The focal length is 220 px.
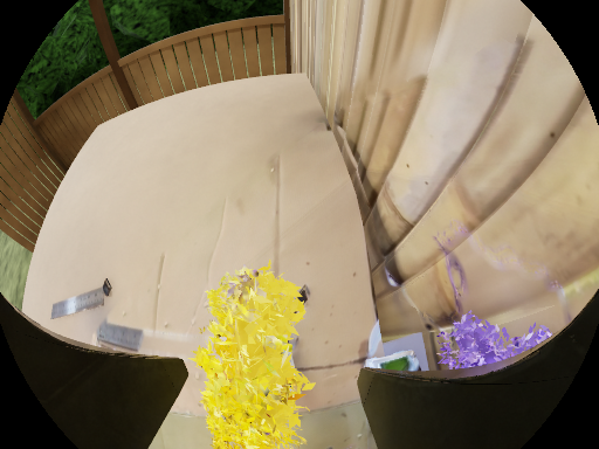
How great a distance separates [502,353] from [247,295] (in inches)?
5.98

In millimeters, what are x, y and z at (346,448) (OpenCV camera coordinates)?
(60, 283, 164)

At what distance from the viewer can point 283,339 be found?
6.3cm

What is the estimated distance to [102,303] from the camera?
250mm

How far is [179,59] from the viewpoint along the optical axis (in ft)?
3.54

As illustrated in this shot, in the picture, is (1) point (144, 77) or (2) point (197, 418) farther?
(1) point (144, 77)

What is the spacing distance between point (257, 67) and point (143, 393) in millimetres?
1765

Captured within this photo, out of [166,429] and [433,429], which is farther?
[166,429]

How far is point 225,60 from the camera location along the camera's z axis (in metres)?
1.19

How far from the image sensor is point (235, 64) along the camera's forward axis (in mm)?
1241

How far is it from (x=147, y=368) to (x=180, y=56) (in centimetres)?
180.4

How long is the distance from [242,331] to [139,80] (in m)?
1.98

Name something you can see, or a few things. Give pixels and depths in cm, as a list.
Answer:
- purple bonsai (476, 349): 8.9 cm
- yellow bonsai (250, 324): 6.7 cm

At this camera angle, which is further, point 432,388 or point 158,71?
point 158,71

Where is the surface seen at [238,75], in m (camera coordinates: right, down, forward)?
(-0.462, -1.122, 1.321)

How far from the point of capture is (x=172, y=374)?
0.07m

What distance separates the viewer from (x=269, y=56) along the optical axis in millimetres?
1232

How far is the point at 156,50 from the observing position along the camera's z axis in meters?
0.95
